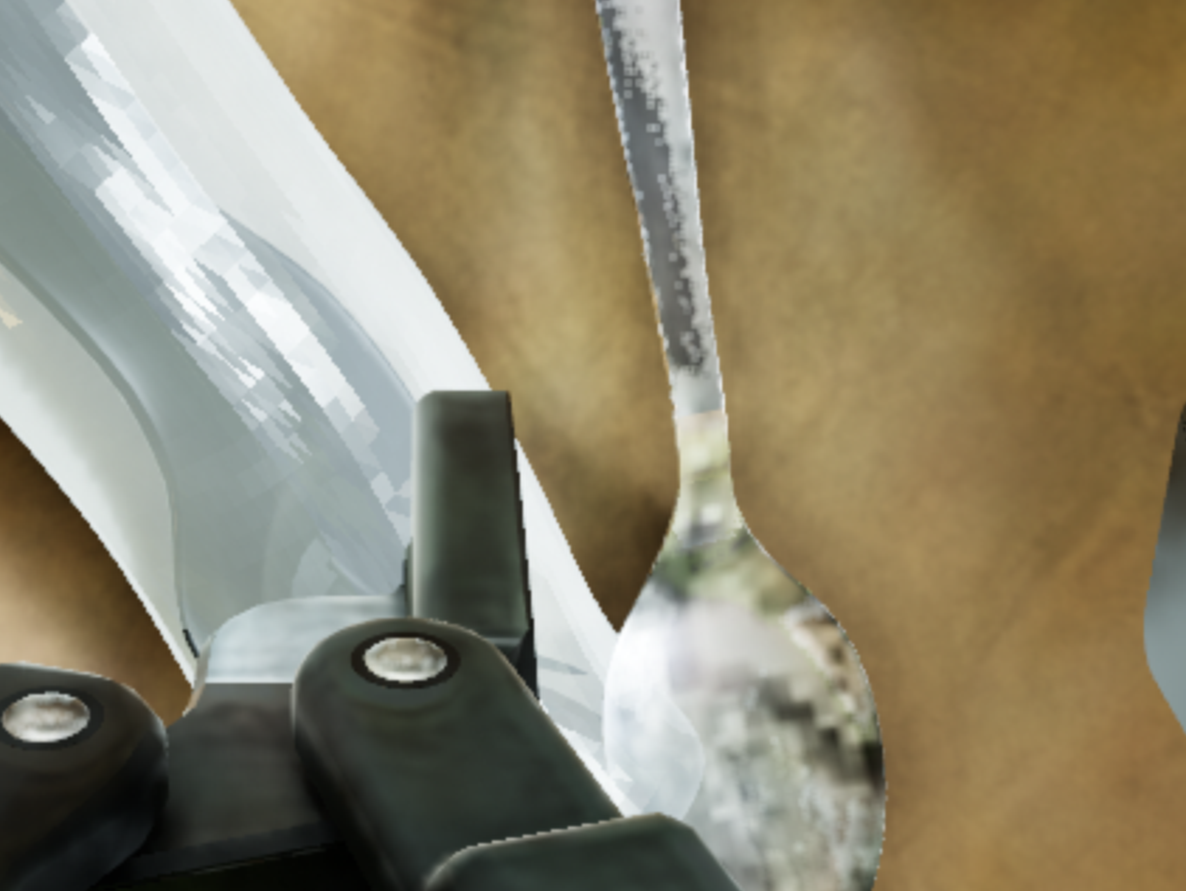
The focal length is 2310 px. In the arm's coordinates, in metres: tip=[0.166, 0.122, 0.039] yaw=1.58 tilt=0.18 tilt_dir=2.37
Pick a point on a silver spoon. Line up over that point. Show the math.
Silver spoon: pixel (701, 605)
Going straight down, the gripper lands at: (562, 215)
Error right in the picture ≈ 0.018 m
Error up in the picture ≈ -0.047 m
Picture right, in the arm's axes = (cos(yaw), sin(yaw)) = (cos(1.58), sin(1.58)) = (-0.009, 1.000)
Picture up, in the arm's axes = (-sin(yaw), cos(yaw)) = (-1.000, -0.009)
Move = error right · picture right + error up · picture up = 0.018 · (-0.009, 1.000) + (-0.047) · (-1.000, -0.009) = (0.047, 0.018) m
Goal = tip + move = (0.166, 0.122) + (0.047, 0.018) = (0.213, 0.140) m
Distance to move = √(0.047² + 0.018²) = 0.050 m
Already lined up (within 0.02 m)? 0.050 ≥ 0.02, so no
